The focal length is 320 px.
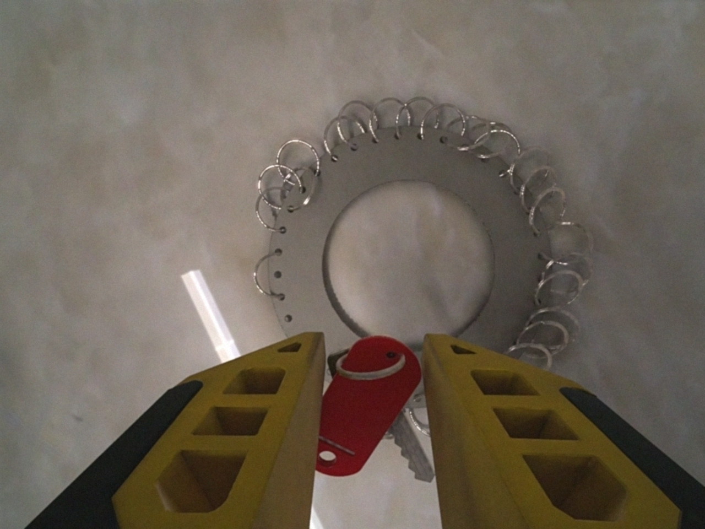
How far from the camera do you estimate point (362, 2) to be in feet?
0.565

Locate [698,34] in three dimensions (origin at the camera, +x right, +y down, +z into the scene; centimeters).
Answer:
(17.4, -11.5, 16.3)

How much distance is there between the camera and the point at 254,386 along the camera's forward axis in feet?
0.243

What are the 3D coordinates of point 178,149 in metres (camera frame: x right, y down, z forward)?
(-0.093, -0.062, 0.175)

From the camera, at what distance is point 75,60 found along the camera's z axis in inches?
7.05

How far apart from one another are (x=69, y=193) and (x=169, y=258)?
6.7 cm

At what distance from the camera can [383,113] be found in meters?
0.170

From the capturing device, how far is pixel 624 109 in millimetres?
164

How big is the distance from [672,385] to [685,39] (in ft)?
0.566

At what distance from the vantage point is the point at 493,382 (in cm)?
7.2

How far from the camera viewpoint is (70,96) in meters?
0.179

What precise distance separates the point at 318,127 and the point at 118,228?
0.394 feet

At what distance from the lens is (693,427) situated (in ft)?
0.516

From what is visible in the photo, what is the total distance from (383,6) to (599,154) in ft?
0.444
